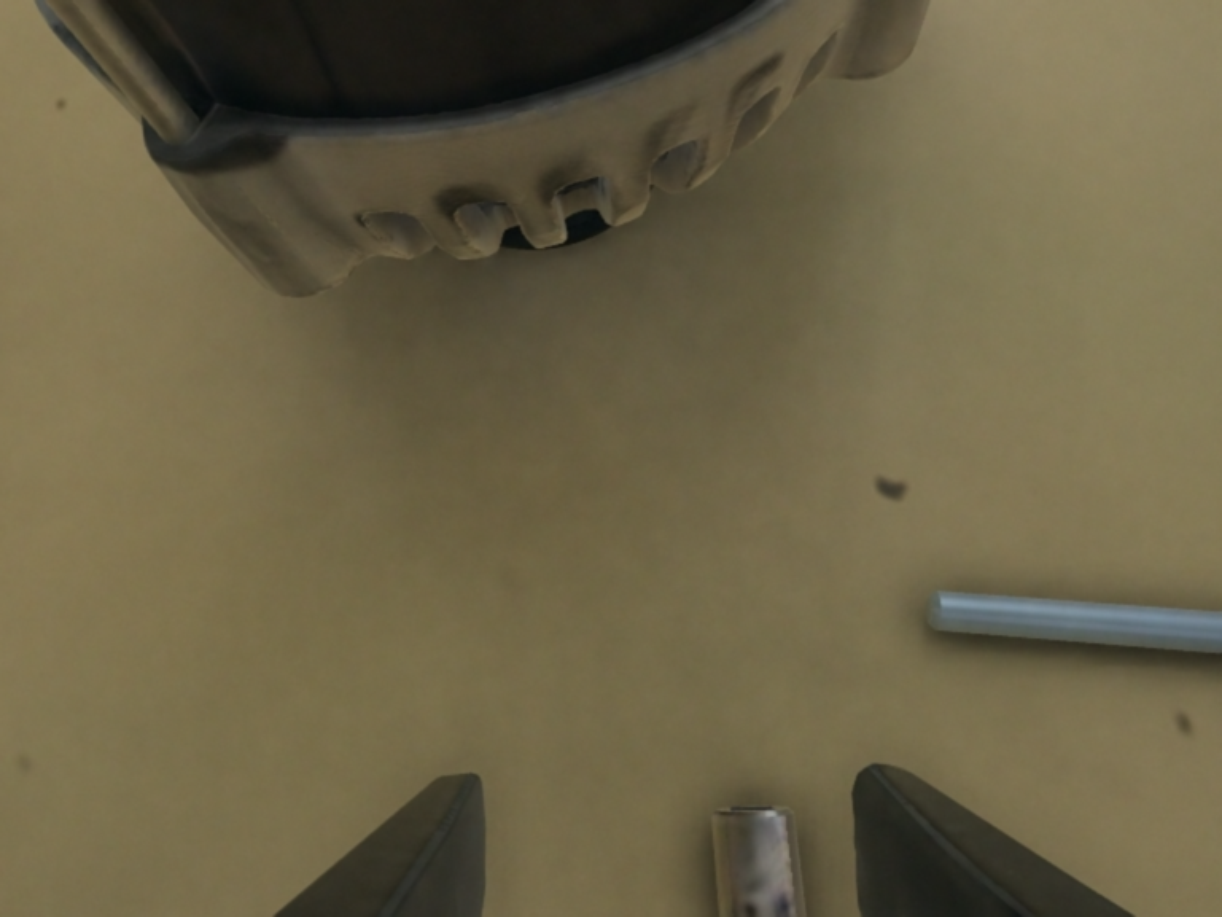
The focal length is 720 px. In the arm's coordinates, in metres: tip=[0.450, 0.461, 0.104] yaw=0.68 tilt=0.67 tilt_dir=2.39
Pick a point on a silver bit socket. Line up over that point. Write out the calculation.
Silver bit socket: at (762, 847)
Spot straight below the gripper: (676, 793)
Gap right in the image ~ 0.011 m
Gap up in the image ~ -0.007 m
Image right, in the arm's axes = (cos(yaw), sin(yaw)) = (cos(0.68), sin(0.68)) = (0.778, 0.629)
Image up, in the arm's axes = (-sin(yaw), cos(yaw)) = (-0.629, 0.778)
Move = gap right * image right + gap up * image up = 0.011 * (0.778, 0.629) + (-0.007) * (-0.629, 0.778) = (0.013, 0.001) m
New position = tip + move = (0.450, 0.461) + (0.013, 0.001) = (0.463, 0.462) m
Length of the move = sqrt(0.013**2 + 0.001**2) = 0.013 m
Lined up to begin with (within 0.02 m)? 0.013 < 0.02, so yes
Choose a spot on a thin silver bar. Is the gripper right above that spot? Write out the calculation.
Thin silver bar: at (1141, 626)
Spot straight below the gripper: (676, 793)
Gap right in the image ~ 0.073 m
Gap up in the image ~ 0.025 m
Image right, in the arm's axes = (cos(yaw), sin(yaw)) = (cos(0.68), sin(0.68)) = (0.778, 0.629)
Image up, in the arm's axes = (-sin(yaw), cos(yaw)) = (-0.629, 0.778)
Move = gap right * image right + gap up * image up = 0.073 * (0.778, 0.629) + 0.025 * (-0.629, 0.778) = (0.041, 0.065) m
New position = tip + move = (0.450, 0.461) + (0.041, 0.065) = (0.491, 0.526) m
Length of the move = sqrt(0.041**2 + 0.065**2) = 0.077 m
Lined up (within 0.02 m)? 0.077 >= 0.02, so no
